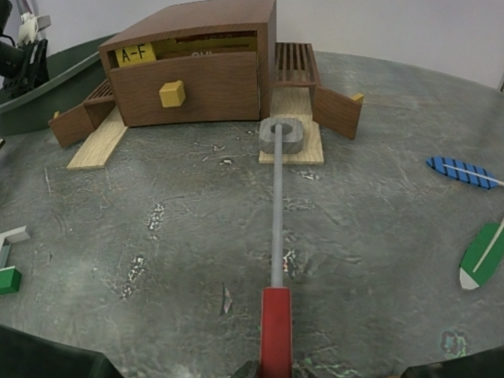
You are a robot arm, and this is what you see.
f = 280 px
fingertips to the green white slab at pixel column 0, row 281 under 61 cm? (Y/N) Y
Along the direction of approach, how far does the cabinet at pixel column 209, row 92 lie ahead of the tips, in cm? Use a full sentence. Looking down the gripper's axis, the fingertips are behind the cabinet at pixel column 209, row 92 by 21.2 cm.
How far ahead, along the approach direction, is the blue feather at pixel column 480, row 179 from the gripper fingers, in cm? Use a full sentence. The forward distance from the fingertips along the gripper's pointing direction to the blue feather at pixel column 480, row 179 is 16.1 cm.
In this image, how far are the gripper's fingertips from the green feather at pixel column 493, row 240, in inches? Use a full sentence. Distance from the claw tips to the green feather at pixel column 493, row 240 is estimated at 8.3 in.
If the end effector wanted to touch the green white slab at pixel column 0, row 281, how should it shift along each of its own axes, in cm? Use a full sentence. Measured from the fingertips in the gripper's frame, the green white slab at pixel column 0, row 281 lies 25.2 cm left, 1.6 cm down and 4.0 cm forward.
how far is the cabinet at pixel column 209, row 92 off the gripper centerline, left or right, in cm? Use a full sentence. The side offset from the fingertips to the cabinet at pixel column 209, row 92 works out to 7.2 cm left.
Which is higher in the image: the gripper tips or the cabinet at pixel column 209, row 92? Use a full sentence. In the image, the cabinet at pixel column 209, row 92 appears higher than the gripper tips.
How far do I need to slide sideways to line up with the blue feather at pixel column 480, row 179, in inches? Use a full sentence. The sideways correction needed to align the end effector with the blue feather at pixel column 480, row 179 is 8.5 in right.
